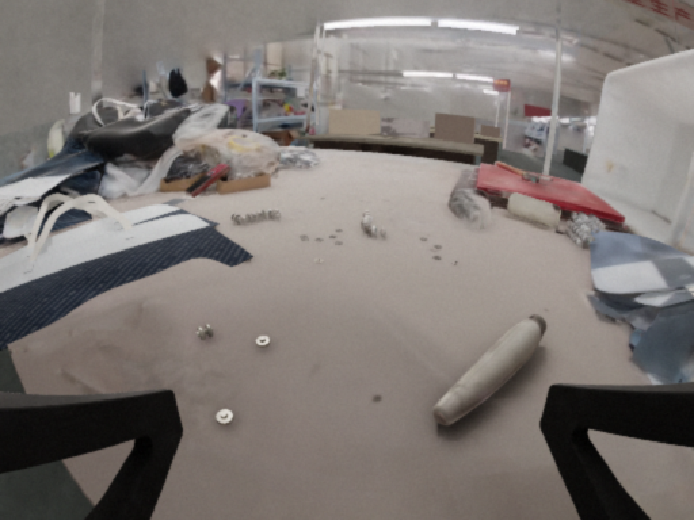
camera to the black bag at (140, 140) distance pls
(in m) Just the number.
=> 0.710
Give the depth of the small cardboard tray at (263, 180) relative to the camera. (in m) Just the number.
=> 0.775
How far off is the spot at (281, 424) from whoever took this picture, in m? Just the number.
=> 0.189
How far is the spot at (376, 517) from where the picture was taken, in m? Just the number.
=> 0.131
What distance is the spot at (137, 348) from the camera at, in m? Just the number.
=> 0.240
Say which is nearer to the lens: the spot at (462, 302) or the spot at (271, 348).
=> spot at (271, 348)
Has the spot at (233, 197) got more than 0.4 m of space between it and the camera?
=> Yes
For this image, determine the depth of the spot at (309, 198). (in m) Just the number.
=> 0.685
